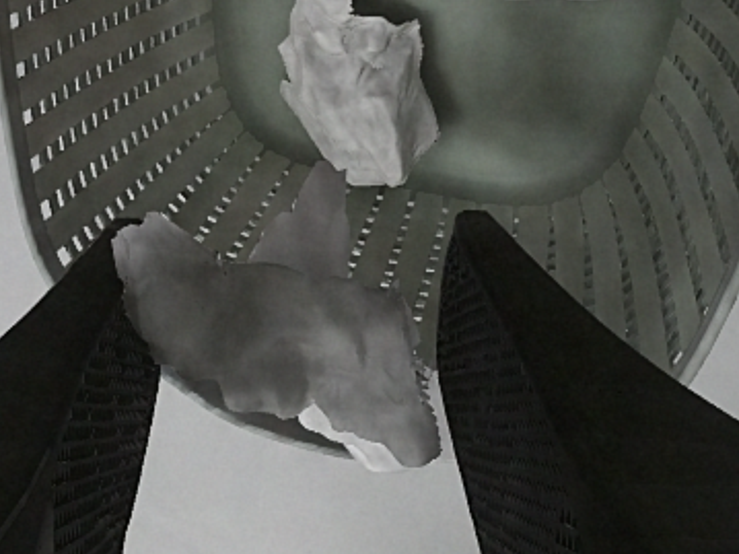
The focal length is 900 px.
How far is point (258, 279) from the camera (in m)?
0.103
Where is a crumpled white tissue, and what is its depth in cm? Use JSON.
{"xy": [369, 128], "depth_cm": 24.2}
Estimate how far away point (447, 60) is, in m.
0.254
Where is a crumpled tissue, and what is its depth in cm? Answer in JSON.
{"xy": [202, 314], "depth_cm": 10.7}
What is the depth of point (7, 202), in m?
0.332
